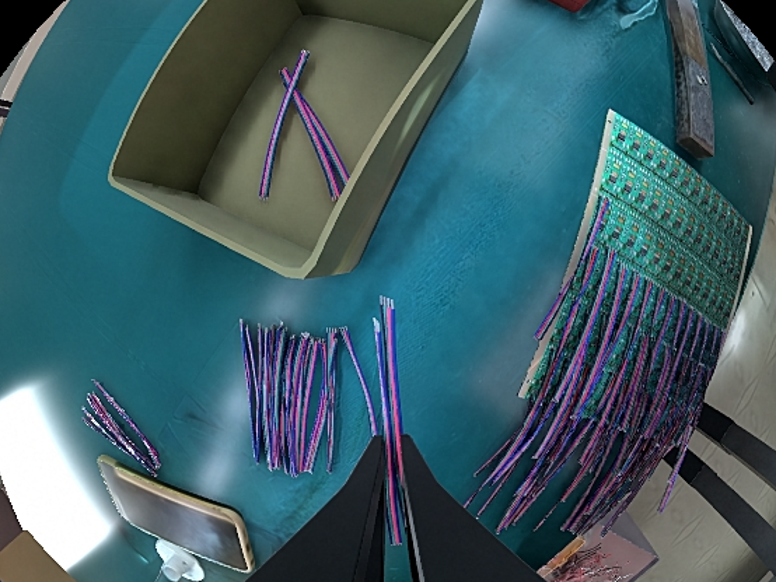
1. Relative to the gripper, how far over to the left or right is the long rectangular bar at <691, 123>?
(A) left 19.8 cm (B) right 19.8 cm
(B) right 19.8 cm
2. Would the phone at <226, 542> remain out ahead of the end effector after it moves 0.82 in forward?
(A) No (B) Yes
(B) Yes
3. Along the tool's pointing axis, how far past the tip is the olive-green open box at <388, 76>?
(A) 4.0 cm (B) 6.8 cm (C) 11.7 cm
(C) 11.7 cm
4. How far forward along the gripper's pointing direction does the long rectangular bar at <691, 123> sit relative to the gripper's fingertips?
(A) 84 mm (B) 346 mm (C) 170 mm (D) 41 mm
(A) 84 mm
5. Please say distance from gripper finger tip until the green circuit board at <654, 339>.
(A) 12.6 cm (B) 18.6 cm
(B) 18.6 cm
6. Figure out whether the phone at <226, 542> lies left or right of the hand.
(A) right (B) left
(B) left
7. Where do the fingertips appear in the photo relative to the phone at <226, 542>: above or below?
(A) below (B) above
(B) above
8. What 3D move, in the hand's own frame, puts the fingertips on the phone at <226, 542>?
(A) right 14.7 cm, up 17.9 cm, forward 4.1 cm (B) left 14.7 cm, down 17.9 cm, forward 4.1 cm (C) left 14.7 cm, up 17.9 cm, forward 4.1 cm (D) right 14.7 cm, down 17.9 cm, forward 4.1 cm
(B) left 14.7 cm, down 17.9 cm, forward 4.1 cm
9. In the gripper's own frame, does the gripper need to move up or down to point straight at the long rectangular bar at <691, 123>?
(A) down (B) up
(B) up
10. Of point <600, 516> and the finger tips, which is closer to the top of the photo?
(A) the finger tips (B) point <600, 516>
(A) the finger tips
